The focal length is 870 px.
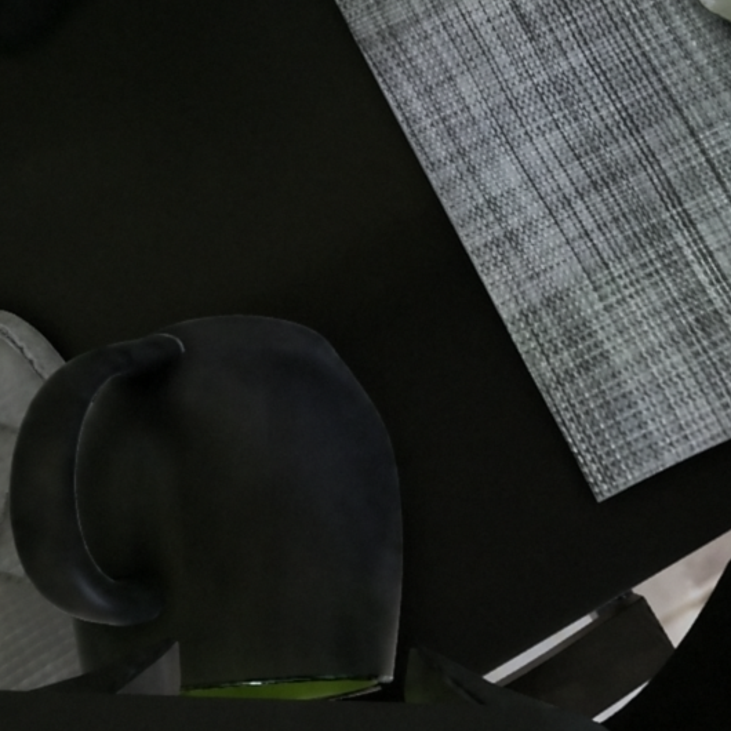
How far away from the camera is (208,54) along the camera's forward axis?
357mm

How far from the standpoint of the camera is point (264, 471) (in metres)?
0.233

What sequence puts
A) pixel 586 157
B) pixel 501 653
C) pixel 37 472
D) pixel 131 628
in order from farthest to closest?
pixel 586 157
pixel 501 653
pixel 131 628
pixel 37 472

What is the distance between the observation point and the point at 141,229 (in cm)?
34.5

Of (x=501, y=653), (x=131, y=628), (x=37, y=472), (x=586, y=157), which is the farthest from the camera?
(x=586, y=157)

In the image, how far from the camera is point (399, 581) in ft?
0.857

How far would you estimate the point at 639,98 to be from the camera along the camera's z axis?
1.176 feet

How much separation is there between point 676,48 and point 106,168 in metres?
0.239

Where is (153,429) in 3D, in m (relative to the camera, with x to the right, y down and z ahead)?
(-0.058, 0.018, 0.238)

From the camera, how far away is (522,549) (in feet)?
1.093

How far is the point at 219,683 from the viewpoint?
0.715 feet

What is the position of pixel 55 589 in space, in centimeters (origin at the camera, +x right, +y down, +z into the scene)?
(-7.3, 5.2, 20.3)

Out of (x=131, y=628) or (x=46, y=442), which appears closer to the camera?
(x=46, y=442)

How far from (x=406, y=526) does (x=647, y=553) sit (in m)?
0.090

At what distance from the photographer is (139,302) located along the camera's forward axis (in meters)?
0.341

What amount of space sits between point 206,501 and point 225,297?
0.131 m

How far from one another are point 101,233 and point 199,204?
0.041 m

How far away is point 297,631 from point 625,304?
190mm

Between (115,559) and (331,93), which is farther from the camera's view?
(331,93)

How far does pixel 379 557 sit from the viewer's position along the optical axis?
24.8 centimetres

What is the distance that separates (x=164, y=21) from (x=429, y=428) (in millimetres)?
202

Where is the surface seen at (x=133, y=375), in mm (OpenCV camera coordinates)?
(-68, 3, 253)

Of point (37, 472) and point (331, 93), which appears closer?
point (37, 472)
